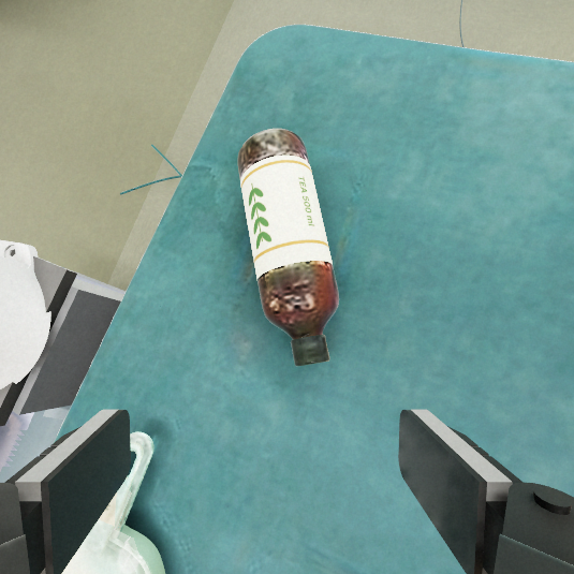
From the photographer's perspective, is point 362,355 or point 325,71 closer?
point 362,355

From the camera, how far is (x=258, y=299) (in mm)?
305

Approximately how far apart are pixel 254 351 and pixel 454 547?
232 millimetres

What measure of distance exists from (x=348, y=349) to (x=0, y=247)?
37.9cm

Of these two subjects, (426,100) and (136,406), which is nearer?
(136,406)

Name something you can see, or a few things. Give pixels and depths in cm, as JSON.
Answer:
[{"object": "dark brown drink bottle", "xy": [280, 256], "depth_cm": 24.4}]

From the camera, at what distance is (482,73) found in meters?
0.332

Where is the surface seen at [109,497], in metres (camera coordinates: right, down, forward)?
(-0.049, 0.058, 0.083)

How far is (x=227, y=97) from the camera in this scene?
14.09 inches

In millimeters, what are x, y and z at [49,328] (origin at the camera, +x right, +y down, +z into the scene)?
(-251, 45, 320)

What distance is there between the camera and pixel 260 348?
11.59 inches

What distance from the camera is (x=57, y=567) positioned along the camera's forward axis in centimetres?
6.1

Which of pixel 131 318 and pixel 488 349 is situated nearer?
pixel 488 349

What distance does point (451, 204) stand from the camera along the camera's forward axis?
0.306 m

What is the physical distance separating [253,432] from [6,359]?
0.789ft

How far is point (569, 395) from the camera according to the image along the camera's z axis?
264mm

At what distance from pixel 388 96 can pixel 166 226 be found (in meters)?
0.262

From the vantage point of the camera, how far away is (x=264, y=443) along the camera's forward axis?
27.6 centimetres
